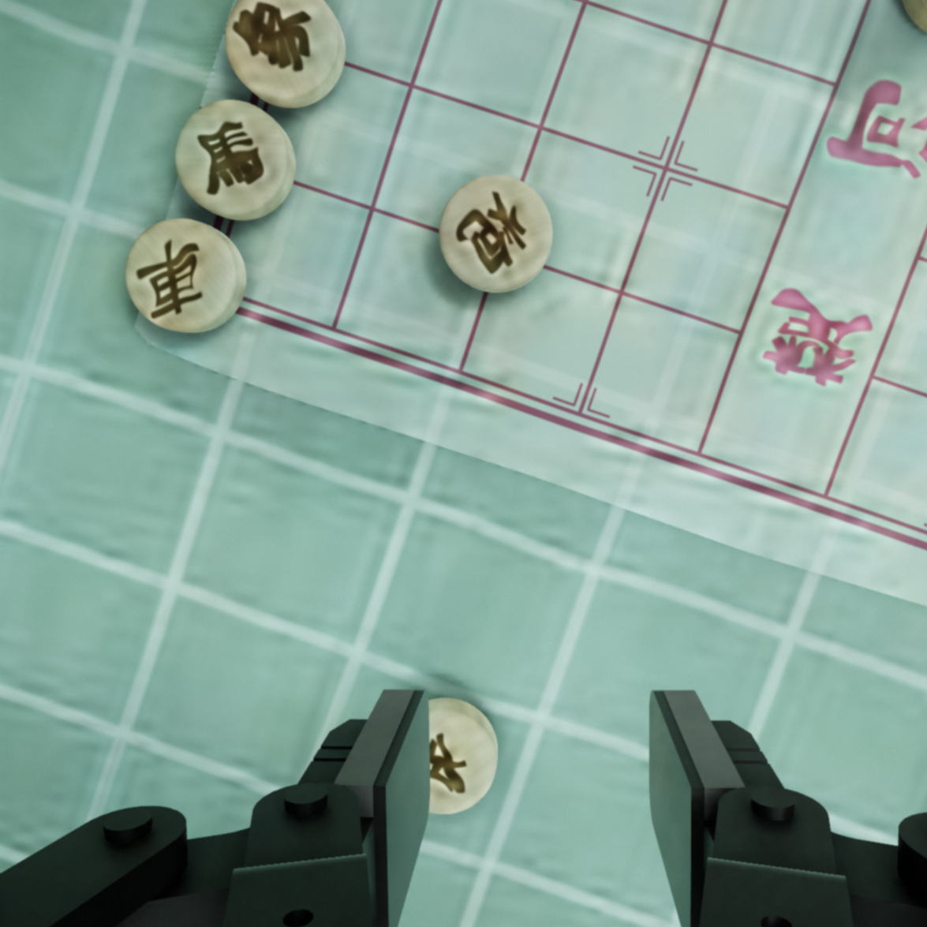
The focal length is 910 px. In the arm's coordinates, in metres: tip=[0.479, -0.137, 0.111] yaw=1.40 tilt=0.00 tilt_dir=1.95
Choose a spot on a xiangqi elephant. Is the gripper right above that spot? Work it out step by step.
Xiangqi elephant: pixel (303, 69)
Spot straight below the gripper: (538, 627)
Offset right in the picture ~ -0.050 m
Offset up in the picture ~ 0.126 m
Picture right, in the arm's axes = (cos(yaw), sin(yaw)) = (cos(1.40), sin(1.40)) = (0.170, 0.985)
Picture up, in the arm's axes = (-sin(yaw), cos(yaw)) = (-0.985, 0.170)
Move = offset right * picture right + offset up * picture up = -0.050 * (0.170, 0.985) + 0.126 * (-0.985, 0.170) = (-0.133, -0.028) m
Goal = tip + move = (0.479, -0.137) + (-0.133, -0.028) = (0.346, -0.165) m
Length of the move = sqrt((-0.133)**2 + (-0.028)**2) = 0.136 m
Lined up (within 0.02 m)? 0.136 >= 0.02, so no
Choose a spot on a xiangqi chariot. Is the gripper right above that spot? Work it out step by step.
Xiangqi chariot: pixel (207, 270)
Spot straight below the gripper: (538, 627)
Offset right in the picture ~ -0.072 m
Offset up in the picture ~ 0.083 m
Picture right, in the arm's axes = (cos(yaw), sin(yaw)) = (cos(1.40), sin(1.40)) = (0.170, 0.985)
Picture up, in the arm's axes = (-sin(yaw), cos(yaw)) = (-0.985, 0.170)
Move = offset right * picture right + offset up * picture up = -0.072 * (0.170, 0.985) + 0.083 * (-0.985, 0.170) = (-0.094, -0.057) m
Goal = tip + move = (0.479, -0.137) + (-0.094, -0.057) = (0.385, -0.194) m
Length of the move = sqrt((-0.094)**2 + (-0.057)**2) = 0.110 m
Lined up (within 0.02 m)? 0.110 >= 0.02, so no
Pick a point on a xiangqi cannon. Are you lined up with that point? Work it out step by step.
Xiangqi cannon: pixel (500, 228)
Spot straight below the gripper: (538, 627)
Offset right in the picture ~ -0.008 m
Offset up in the picture ~ 0.092 m
Picture right, in the arm's axes = (cos(yaw), sin(yaw)) = (cos(1.40), sin(1.40)) = (0.170, 0.985)
Picture up, in the arm's axes = (-sin(yaw), cos(yaw)) = (-0.985, 0.170)
Move = offset right * picture right + offset up * picture up = -0.008 * (0.170, 0.985) + 0.092 * (-0.985, 0.170) = (-0.092, 0.008) m
Goal = tip + move = (0.479, -0.137) + (-0.092, 0.008) = (0.387, -0.129) m
Length of the move = sqrt((-0.092)**2 + 0.008**2) = 0.092 m
Lined up (within 0.02 m)? 0.092 >= 0.02, so no
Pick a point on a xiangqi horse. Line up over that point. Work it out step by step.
Xiangqi horse: pixel (223, 168)
Spot straight below the gripper: (538, 627)
Offset right in the picture ~ -0.068 m
Offset up in the picture ~ 0.106 m
Picture right, in the arm's axes = (cos(yaw), sin(yaw)) = (cos(1.40), sin(1.40)) = (0.170, 0.985)
Picture up, in the arm's axes = (-sin(yaw), cos(yaw)) = (-0.985, 0.170)
Move = offset right * picture right + offset up * picture up = -0.068 * (0.170, 0.985) + 0.106 * (-0.985, 0.170) = (-0.116, -0.049) m
Goal = tip + move = (0.479, -0.137) + (-0.116, -0.049) = (0.363, -0.186) m
Length of the move = sqrt((-0.116)**2 + (-0.049)**2) = 0.126 m
Lined up before moving (within 0.02 m)? 0.126 >= 0.02, so no
